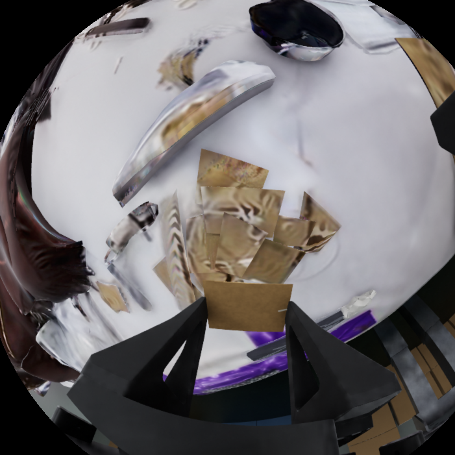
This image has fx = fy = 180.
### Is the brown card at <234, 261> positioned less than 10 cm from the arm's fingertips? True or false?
true

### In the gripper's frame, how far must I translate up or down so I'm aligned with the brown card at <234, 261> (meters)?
You'd move 0.012 m down.

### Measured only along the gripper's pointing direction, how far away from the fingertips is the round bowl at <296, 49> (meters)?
0.068 m or so.

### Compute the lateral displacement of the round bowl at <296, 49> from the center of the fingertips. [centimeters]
I'd say 3.9 cm to the right.

